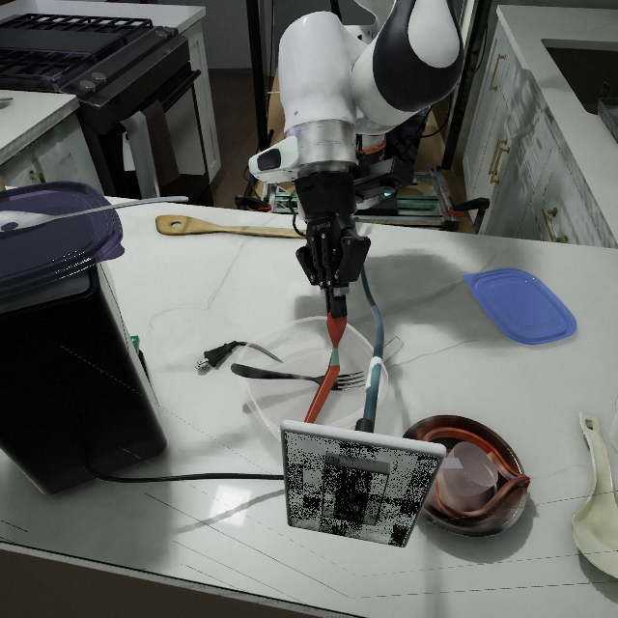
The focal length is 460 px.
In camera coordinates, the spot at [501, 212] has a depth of 1710 mm.
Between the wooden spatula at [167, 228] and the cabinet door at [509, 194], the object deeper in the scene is the cabinet door.
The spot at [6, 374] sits 363 mm from the camera.
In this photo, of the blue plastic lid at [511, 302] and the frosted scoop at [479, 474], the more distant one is the blue plastic lid.
